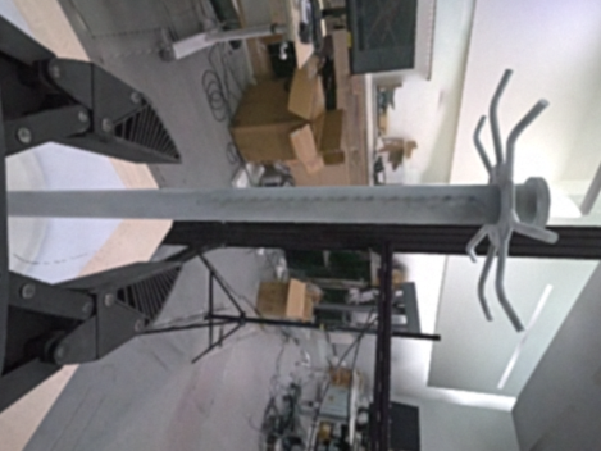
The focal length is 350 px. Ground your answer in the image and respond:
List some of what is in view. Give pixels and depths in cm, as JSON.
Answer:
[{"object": "black stand", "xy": [353, 329], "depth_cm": 141.7}, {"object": "white utensil stand", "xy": [531, 208], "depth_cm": 14.9}]

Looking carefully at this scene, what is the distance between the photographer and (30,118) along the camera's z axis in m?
0.09

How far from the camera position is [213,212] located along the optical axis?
19.0 cm

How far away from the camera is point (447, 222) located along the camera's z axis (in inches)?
6.39

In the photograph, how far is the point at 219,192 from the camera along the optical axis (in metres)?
0.19

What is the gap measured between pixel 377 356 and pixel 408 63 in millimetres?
1367

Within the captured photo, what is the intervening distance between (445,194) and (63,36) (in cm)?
49.0

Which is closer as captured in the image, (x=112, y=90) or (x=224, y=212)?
(x=112, y=90)

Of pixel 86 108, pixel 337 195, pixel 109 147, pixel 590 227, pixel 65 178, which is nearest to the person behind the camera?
pixel 86 108

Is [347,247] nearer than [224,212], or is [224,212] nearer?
[224,212]

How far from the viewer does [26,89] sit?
101mm

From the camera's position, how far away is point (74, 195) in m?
0.21

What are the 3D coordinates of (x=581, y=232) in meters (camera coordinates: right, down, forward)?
(0.888, 0.021, 1.105)

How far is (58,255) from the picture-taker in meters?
0.40

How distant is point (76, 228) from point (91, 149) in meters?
0.33

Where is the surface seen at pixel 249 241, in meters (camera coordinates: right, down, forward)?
(-0.202, 0.061, 1.365)

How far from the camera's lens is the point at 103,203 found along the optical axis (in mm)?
208

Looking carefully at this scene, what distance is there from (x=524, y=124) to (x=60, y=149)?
45.1 cm
